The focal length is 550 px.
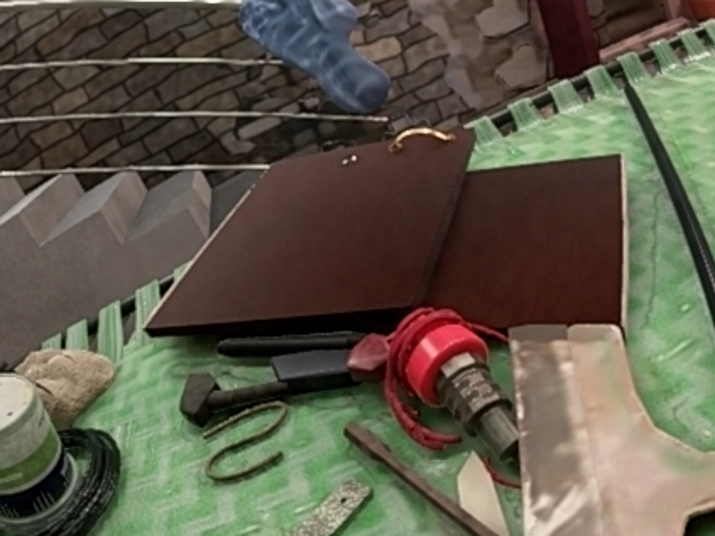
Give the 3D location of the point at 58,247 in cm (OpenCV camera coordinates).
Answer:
(-96.6, -6.8, 158.5)

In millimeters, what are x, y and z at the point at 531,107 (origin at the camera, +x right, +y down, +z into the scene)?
(272, -251, 800)

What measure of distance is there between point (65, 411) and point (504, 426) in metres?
0.501

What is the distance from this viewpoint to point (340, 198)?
0.692 meters

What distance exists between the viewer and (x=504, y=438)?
34.2cm

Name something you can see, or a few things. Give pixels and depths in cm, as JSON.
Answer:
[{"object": "hammer", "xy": [198, 388], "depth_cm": 51.5}, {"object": "brown panel", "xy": [528, 215], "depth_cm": 54.8}, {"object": "cabinet door", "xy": [254, 274], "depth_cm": 62.5}]

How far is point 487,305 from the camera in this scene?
471mm

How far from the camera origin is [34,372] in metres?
0.610

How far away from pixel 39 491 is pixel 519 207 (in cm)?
56.0

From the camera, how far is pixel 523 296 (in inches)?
18.18

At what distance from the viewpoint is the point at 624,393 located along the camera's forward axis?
1.091ft

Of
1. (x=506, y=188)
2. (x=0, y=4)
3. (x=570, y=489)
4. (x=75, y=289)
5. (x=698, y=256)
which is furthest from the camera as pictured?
(x=75, y=289)

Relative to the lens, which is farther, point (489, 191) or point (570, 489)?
point (489, 191)

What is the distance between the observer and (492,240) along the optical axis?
1.766 feet

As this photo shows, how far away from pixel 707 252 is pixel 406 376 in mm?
282

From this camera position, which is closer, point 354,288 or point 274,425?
point 274,425

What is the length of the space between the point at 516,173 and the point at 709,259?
0.881 feet

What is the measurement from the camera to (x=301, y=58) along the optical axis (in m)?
1.533
